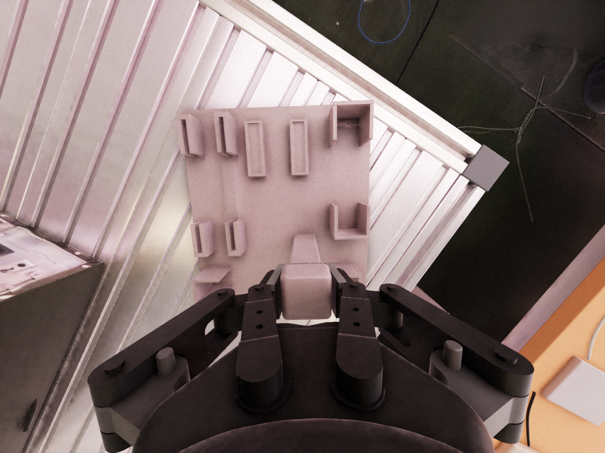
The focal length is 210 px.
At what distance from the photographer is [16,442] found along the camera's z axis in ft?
0.994

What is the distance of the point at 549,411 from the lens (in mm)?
369

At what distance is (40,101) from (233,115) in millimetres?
229

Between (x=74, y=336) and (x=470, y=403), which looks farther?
(x=74, y=336)

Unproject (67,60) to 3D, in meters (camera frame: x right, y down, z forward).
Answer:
(-0.255, -0.181, 0.227)

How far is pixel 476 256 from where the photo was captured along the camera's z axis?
3.476 feet

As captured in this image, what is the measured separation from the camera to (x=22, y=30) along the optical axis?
22.1 centimetres

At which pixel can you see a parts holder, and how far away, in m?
[309, 206], 0.246 m

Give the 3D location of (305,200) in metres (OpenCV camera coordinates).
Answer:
(0.003, -0.030, 0.245)

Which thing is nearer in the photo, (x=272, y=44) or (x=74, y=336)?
(x=272, y=44)

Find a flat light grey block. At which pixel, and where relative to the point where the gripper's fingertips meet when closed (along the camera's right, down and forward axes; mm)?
(581, 383), offset (457, 221, 192)

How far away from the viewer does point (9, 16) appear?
0.219m

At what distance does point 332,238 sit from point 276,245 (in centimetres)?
6.9

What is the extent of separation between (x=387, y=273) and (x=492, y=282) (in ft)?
3.996

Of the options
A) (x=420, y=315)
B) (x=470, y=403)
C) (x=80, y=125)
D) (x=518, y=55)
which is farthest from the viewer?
(x=518, y=55)

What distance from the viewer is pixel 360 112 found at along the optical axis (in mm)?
211

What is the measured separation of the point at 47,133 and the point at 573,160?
1735 mm

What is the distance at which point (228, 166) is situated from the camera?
238 mm

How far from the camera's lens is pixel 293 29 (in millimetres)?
222
